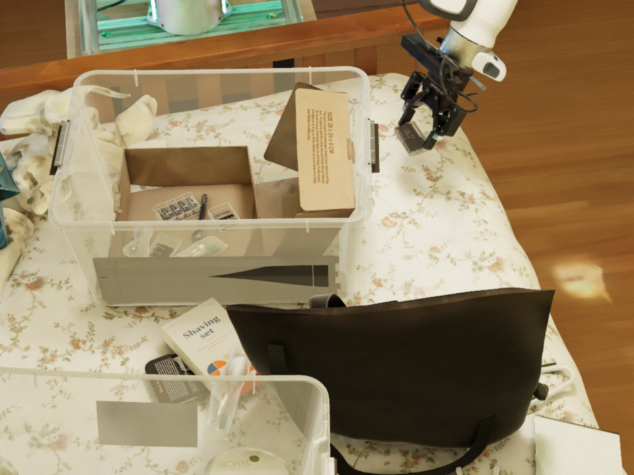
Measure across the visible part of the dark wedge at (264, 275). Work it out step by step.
Actual span ≈ 17.7 cm
Edges: (211, 275), (312, 275)
Span in the image = 312 - 211 = 101 px
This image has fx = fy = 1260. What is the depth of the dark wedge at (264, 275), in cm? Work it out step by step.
Depth = focal length * actual span / span in the image = 1260 * 17.7 / 101 = 220.8 cm
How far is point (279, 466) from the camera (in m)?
1.937
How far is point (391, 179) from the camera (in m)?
2.485
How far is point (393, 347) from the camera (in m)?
1.885
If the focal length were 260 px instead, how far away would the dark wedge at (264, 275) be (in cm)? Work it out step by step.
Depth = focal length * actual span / span in the image = 260 * 17.7 / 101 = 45.6 cm
